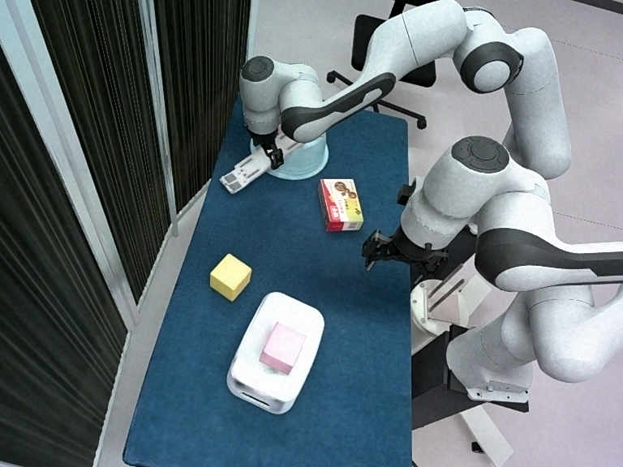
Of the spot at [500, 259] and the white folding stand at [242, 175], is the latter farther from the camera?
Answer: Yes
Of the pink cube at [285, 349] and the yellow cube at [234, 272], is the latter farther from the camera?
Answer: Yes
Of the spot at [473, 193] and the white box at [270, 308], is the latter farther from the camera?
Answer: Yes
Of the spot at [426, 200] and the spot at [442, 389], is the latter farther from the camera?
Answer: Yes
